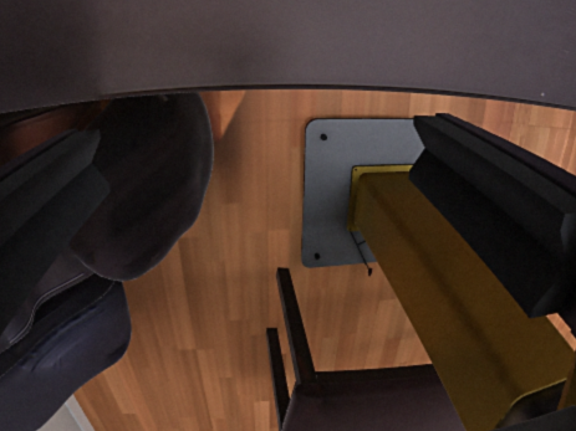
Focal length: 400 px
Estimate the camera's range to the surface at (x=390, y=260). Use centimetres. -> approx. 84.6 cm
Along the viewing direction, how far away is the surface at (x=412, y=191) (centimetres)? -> approx. 92.7 cm
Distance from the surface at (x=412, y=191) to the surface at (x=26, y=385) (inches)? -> approx. 37.1 in
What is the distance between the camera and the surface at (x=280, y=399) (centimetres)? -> approx. 104.5 cm
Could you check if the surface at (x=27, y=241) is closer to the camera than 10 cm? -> yes
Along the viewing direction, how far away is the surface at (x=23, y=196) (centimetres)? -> approx. 6.5 cm
